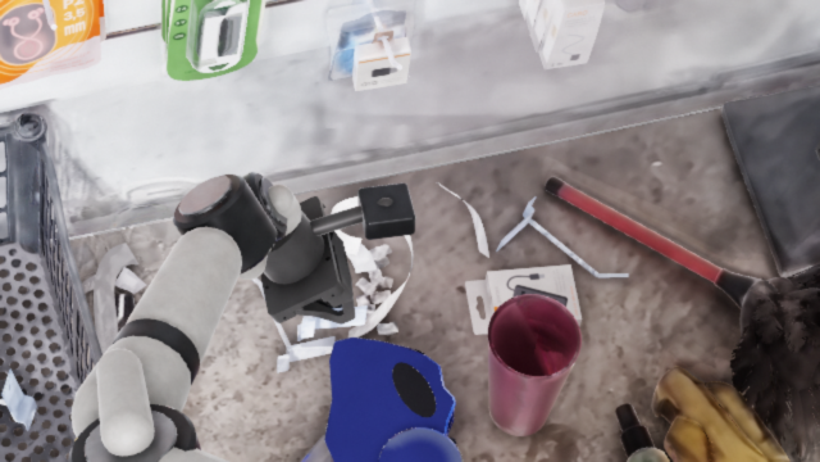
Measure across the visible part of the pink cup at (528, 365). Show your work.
Actual size ≈ 7.7 cm
Edge pixels: (488, 365), (573, 365)
Size in the image = 573 - 488 = 85 px
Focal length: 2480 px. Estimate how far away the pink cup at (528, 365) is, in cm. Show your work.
Distance = focal length · actual size / size in the image = 2480 · 7.7 / 85 = 224.7 cm
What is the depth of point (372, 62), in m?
2.11
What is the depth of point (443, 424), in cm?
216.9
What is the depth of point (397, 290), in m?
2.27
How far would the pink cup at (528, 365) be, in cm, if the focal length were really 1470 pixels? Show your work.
Distance = focal length · actual size / size in the image = 1470 · 7.7 / 85 = 133.2 cm
